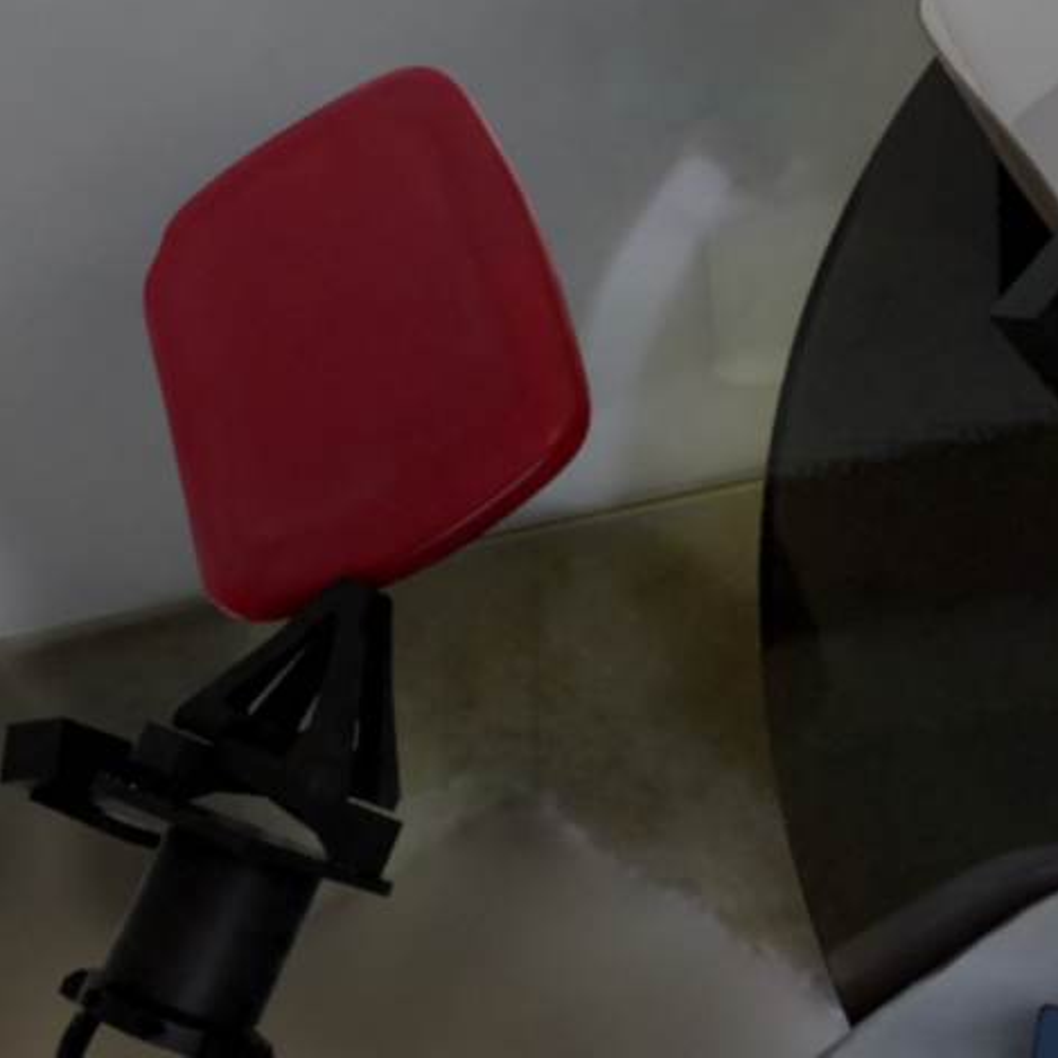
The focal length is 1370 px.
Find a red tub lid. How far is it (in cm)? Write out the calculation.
Pixel: (357, 247)
Endpoints: (162, 400), (557, 275)
Span in the image = √((557 - 162)² + (400 - 275)²) = 414 px
Actual span ≈ 17.5 cm
Distance from the camera = focal length · actual span / span in the image = 1370 · 17.5 / 414 = 57.9 cm
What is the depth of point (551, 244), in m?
1.171
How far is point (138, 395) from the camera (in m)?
1.360
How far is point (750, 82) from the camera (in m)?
1.005
